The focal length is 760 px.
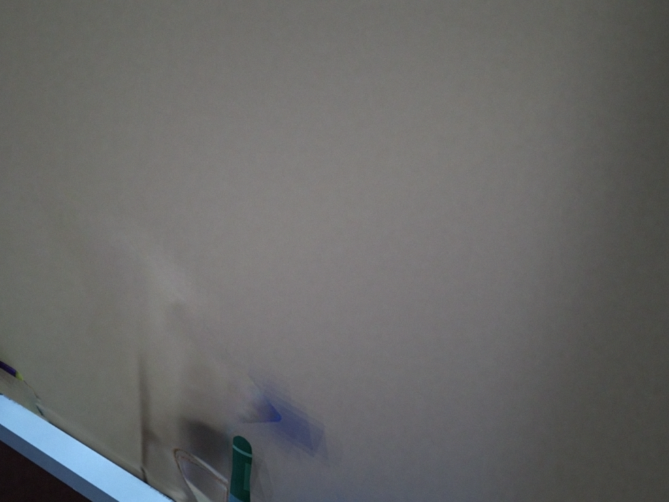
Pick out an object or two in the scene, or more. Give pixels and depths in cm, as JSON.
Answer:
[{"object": "dark green cylinder", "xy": [237, 493], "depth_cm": 83.2}]

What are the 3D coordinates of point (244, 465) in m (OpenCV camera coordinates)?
(-0.095, 0.227, 0.809)

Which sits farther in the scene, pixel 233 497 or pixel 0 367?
pixel 0 367

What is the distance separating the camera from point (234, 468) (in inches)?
32.33

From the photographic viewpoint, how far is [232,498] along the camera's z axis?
0.84 metres

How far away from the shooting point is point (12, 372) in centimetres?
101.3

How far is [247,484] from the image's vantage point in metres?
0.82

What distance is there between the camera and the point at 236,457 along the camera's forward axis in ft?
2.67

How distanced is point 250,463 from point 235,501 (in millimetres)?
65

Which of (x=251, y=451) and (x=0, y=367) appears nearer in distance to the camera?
(x=251, y=451)

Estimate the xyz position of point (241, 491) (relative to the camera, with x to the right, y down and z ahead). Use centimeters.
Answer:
(-10.1, 26.2, 82.8)

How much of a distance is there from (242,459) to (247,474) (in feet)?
0.06

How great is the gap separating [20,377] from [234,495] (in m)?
0.36

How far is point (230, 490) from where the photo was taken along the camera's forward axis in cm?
84.0

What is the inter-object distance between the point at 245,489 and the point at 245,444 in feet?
0.20

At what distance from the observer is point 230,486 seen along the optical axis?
2.749 ft

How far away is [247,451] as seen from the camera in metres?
0.80
